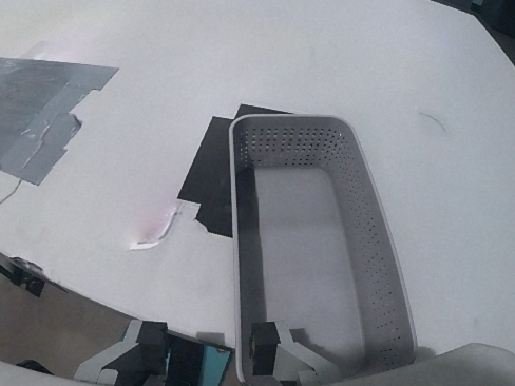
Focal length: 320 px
From the end effector fingertips to pixel (309, 247) it is 108 millimeters.
Measured along the approach axis, the fingertips are short of pixel (508, 242) by 65 millimeters.
The side-to-side move that centers the gripper on pixel (259, 379) is 28 millimeters to the right.
The along-axis distance from the fingertips to pixel (259, 379) works out to 21 millimeters.
The left/right gap between the gripper fingers and pixel (508, 242) measures 262 millimeters to the right.
For the arm to point straight at pixel (259, 379), its up/down shift in the gripper's own frame is 55 millimeters down.
